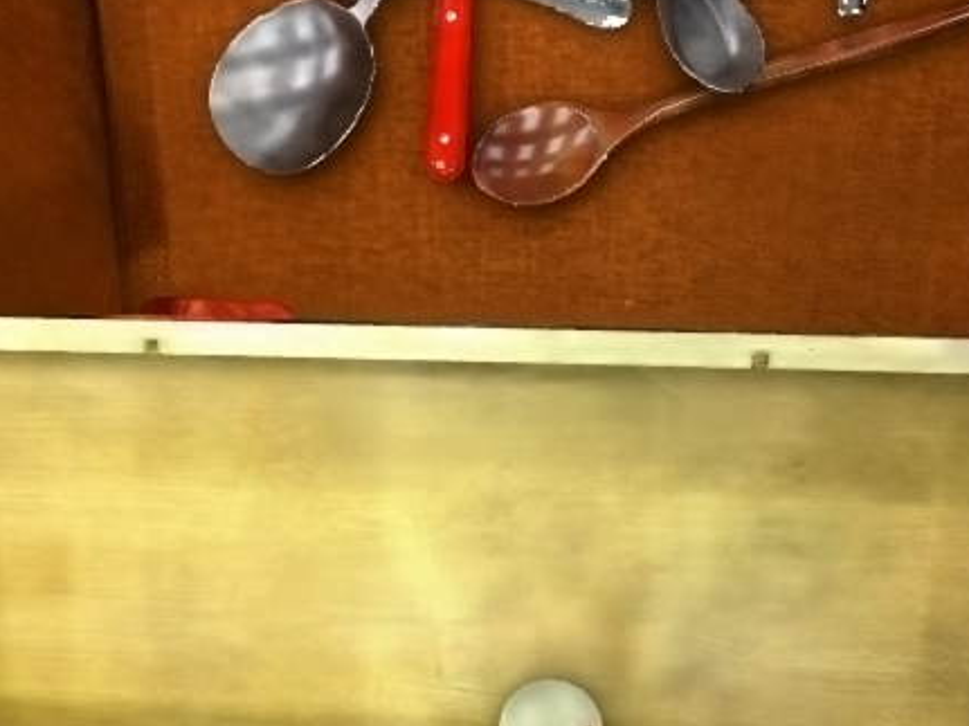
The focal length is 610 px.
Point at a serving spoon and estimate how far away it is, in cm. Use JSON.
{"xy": [293, 50], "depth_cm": 27.6}
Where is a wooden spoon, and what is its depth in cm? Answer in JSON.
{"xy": [536, 153], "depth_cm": 28.1}
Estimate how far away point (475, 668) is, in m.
0.199
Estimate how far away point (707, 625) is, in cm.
19.3
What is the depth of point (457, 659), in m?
0.199
